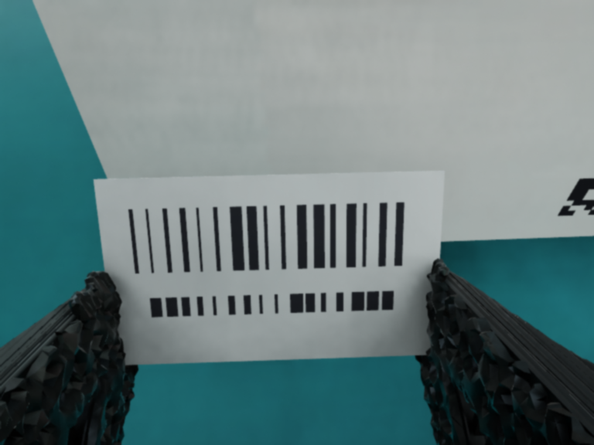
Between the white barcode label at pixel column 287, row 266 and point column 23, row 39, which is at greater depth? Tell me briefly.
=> It would be point column 23, row 39.
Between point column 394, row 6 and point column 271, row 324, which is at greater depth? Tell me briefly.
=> It would be point column 394, row 6.
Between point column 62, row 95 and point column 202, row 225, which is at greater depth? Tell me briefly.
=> It would be point column 62, row 95.
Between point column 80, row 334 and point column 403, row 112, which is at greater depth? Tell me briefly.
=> It would be point column 403, row 112.
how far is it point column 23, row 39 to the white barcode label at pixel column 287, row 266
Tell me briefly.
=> approx 347 mm
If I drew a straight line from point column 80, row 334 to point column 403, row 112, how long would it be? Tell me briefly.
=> Straight line: 94 mm.
